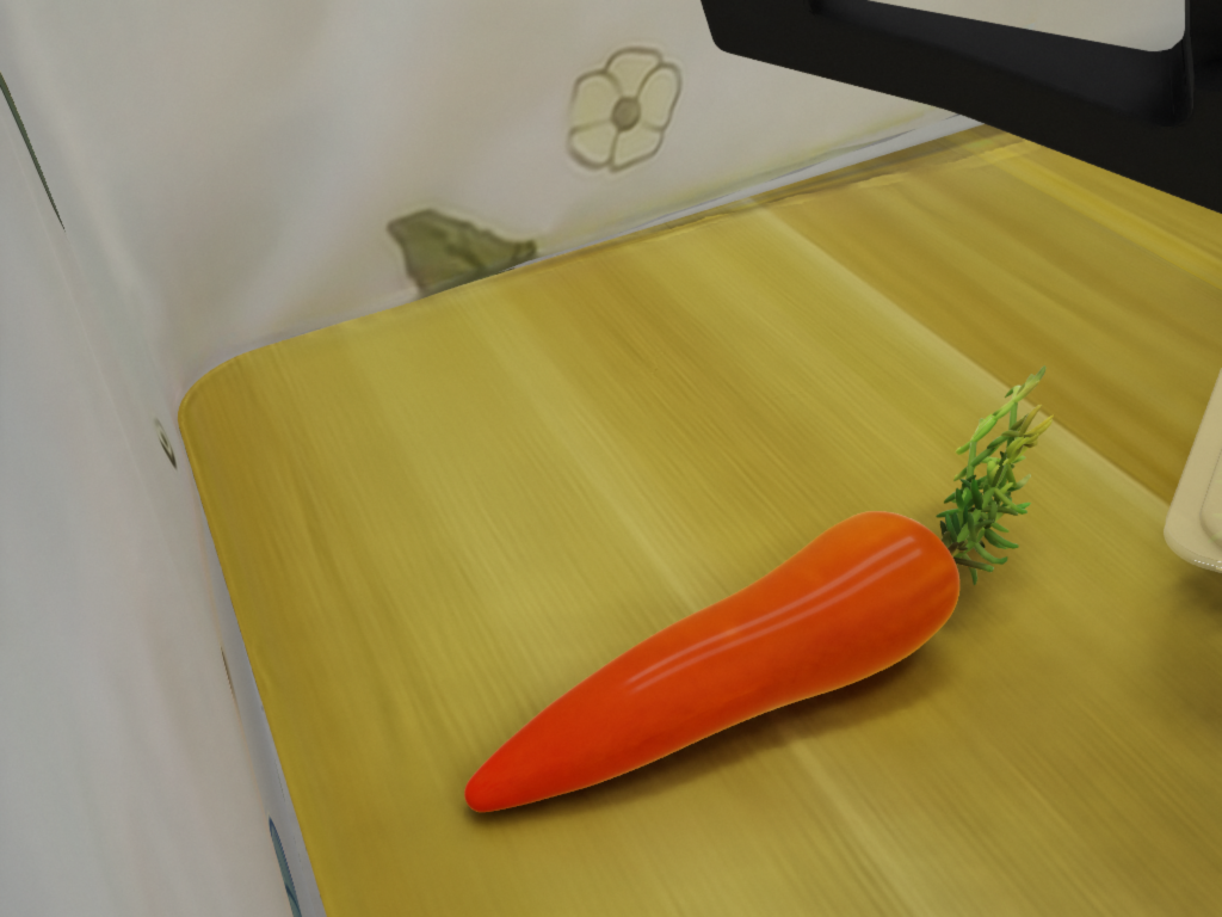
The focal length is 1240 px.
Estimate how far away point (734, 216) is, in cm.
60.0
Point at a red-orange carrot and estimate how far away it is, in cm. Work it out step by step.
Location: (798, 645)
Edge pixels: (754, 581), (828, 691)
Apparent size = √((828 − 754)² + (691 − 581)²) = 133 px
Physical size ≈ 3.6 cm
Distance from the camera = focal length × physical size ÷ apparent size = 1240 × 3.6 ÷ 133 = 33.6 cm
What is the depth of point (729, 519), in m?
0.423
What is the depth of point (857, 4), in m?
0.163
